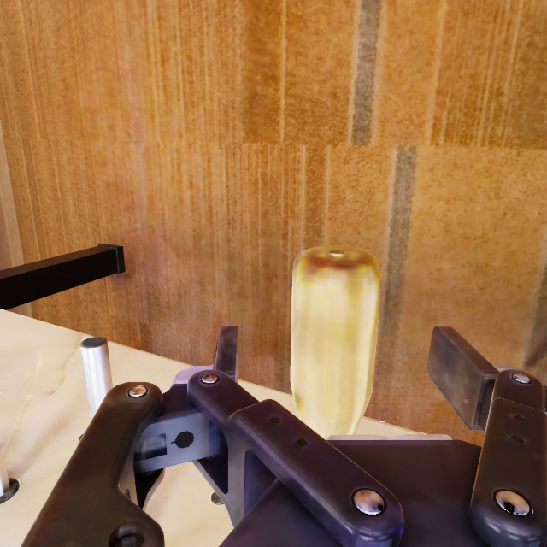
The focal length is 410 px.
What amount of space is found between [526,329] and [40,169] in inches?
61.19

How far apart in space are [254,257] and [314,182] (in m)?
0.27

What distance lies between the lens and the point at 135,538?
71mm

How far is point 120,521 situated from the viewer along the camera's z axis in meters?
0.07

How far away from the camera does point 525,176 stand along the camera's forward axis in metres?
0.81

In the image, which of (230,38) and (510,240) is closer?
(510,240)

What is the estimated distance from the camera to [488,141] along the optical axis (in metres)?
0.82

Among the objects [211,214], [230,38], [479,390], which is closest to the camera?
[479,390]

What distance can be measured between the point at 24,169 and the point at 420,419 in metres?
1.54

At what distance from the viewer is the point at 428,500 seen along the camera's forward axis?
79mm

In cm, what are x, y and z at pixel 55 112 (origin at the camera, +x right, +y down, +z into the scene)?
(-71.4, -52.7, 134.5)

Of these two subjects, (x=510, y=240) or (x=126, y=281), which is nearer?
(x=510, y=240)

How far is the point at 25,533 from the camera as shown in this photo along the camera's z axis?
0.33 m

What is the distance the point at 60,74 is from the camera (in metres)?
1.29

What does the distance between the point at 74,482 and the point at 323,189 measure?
966 millimetres

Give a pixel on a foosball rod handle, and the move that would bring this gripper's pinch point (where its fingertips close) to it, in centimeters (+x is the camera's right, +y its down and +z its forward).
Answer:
(342, 280), offset (0.1, -2.4, -2.3)

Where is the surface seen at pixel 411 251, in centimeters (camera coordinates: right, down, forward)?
(31.6, -5.0, 94.3)

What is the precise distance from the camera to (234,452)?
0.10m
